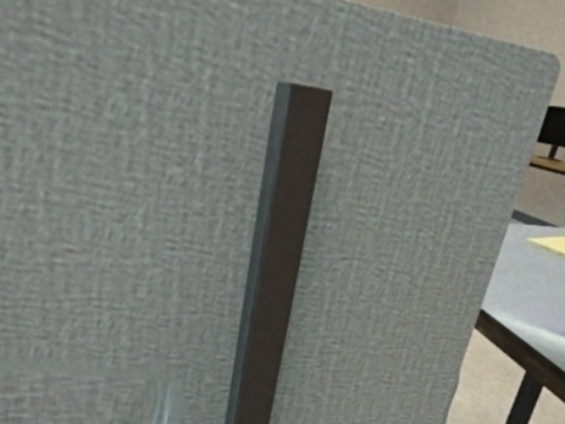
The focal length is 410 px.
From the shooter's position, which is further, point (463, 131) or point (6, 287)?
point (463, 131)

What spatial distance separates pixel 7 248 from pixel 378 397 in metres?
0.248

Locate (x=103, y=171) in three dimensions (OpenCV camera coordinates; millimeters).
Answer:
(-83, -19, 191)

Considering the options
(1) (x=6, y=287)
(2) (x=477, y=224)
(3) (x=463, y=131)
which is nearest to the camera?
(1) (x=6, y=287)

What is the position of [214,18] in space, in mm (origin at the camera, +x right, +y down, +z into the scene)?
(-30, -86, 184)

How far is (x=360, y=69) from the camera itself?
21.2 cm

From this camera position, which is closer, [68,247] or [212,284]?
[68,247]

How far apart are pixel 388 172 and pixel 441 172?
36 mm

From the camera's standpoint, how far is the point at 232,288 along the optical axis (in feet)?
0.756

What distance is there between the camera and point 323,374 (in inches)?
10.67

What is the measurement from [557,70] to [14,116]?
0.291 m

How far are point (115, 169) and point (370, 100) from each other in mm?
133

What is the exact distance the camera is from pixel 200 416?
0.827ft

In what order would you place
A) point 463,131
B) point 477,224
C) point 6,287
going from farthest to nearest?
1. point 477,224
2. point 463,131
3. point 6,287

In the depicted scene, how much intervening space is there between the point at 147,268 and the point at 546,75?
0.254 meters

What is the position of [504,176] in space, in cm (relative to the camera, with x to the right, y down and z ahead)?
(14.0, -2.2, 26.3)

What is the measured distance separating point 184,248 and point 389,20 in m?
0.156

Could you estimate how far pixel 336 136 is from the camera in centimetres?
22.0

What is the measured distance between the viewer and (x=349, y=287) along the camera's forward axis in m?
0.255

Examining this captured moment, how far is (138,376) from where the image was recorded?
230mm

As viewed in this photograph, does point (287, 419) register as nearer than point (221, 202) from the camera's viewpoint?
No

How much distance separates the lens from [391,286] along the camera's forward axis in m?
0.264

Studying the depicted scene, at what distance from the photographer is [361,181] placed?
233 mm
